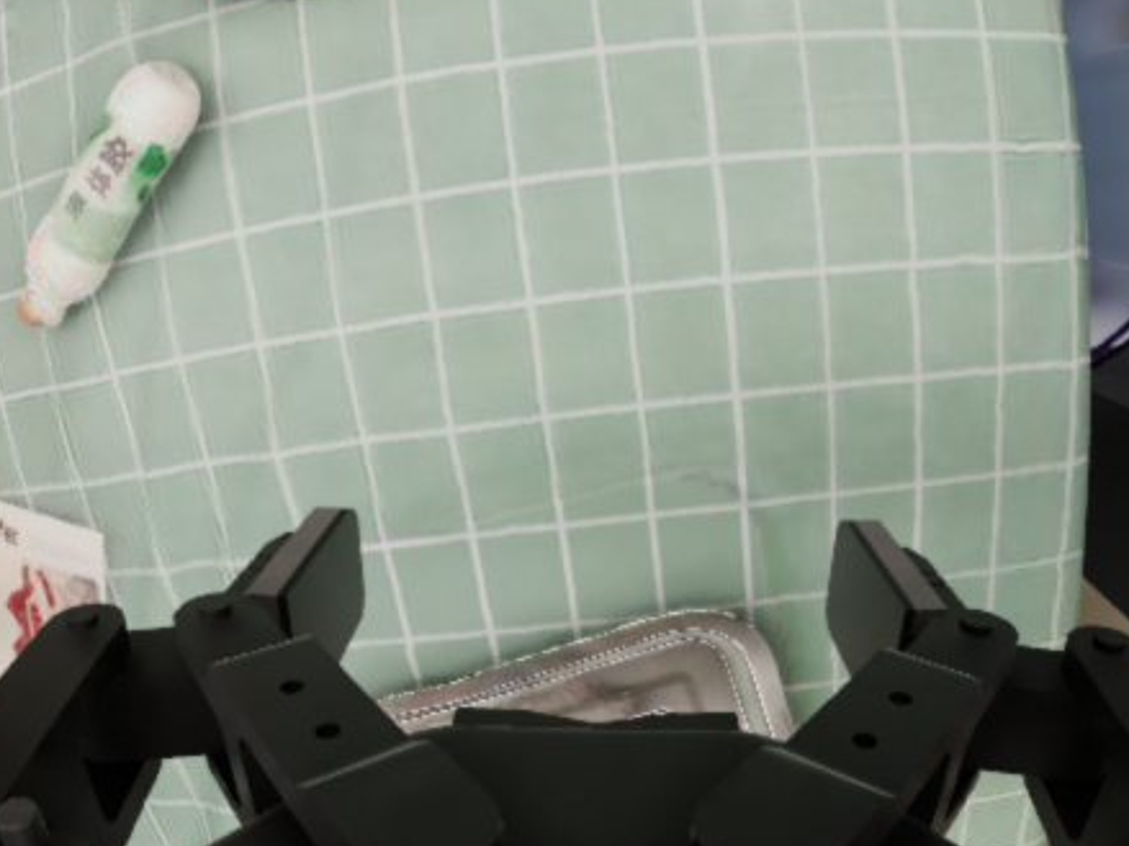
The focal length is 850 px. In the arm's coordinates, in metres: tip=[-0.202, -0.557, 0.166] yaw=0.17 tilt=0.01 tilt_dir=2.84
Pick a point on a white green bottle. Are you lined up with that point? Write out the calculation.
White green bottle: at (117, 155)
Going straight down, the gripper lands at: (603, 355)
Gap right in the picture ≈ -0.190 m
Gap up in the picture ≈ 0.085 m
Picture right, in the arm's axes = (cos(yaw), sin(yaw)) = (cos(0.17), sin(0.17)) = (0.986, 0.169)
Picture up, in the arm's axes = (-sin(yaw), cos(yaw)) = (-0.169, 0.986)
Move = gap right × picture right + gap up × picture up = -0.190 × (0.986, 0.169) + 0.085 × (-0.169, 0.986) = (-0.202, 0.052) m
Goal = tip + move = (-0.202, -0.557) + (-0.202, 0.052) = (-0.404, -0.505) m
Length of the move = √((-0.202)² + 0.052²) = 0.209 m
Lined up (within 0.02 m)? 0.209 ≥ 0.02, so no
